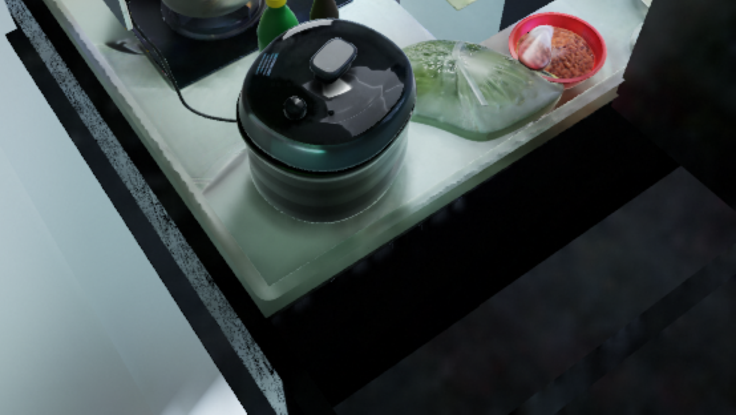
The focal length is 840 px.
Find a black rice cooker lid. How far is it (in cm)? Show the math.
Position in the image: (326, 121)
Edge pixels: (261, 51), (393, 139)
Apparent size = √((393 − 261)² + (139 − 51)²) = 159 px
Physical size ≈ 26.4 cm
Depth = focal length × physical size / apparent size = 840 × 26.4 / 159 = 139.5 cm
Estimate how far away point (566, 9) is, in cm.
174.2
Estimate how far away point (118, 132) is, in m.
1.650
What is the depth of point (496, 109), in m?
1.523
